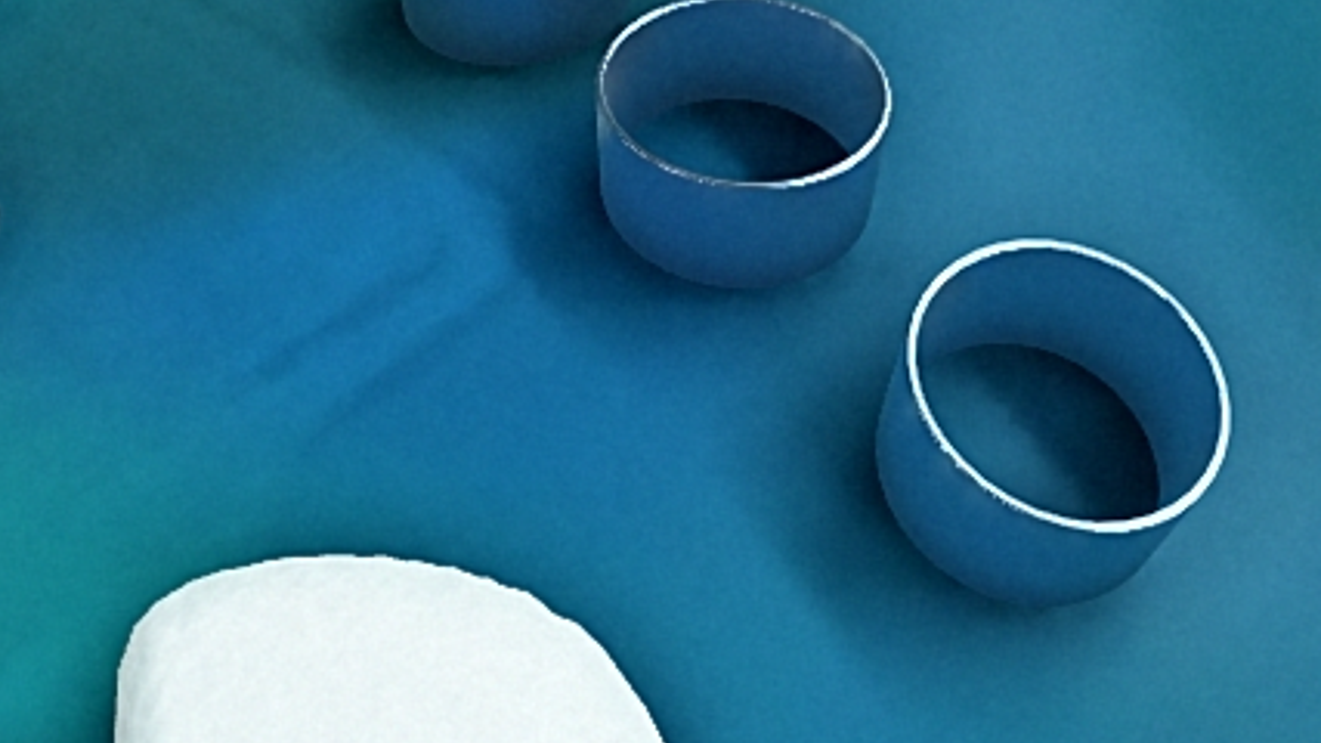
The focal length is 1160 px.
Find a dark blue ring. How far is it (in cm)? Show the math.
Position in the image: (756, 236)
Opposite edges: (597, 140), (884, 140)
Span in the image = 884 − 597 = 287 px
Physical span ≈ 2.1 cm
Distance from the camera = focal length × physical span / span in the image = 1160 × 2.1 / 287 = 8.5 cm
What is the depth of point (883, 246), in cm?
8.6
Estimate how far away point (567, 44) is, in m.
0.098
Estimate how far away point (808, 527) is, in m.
0.075
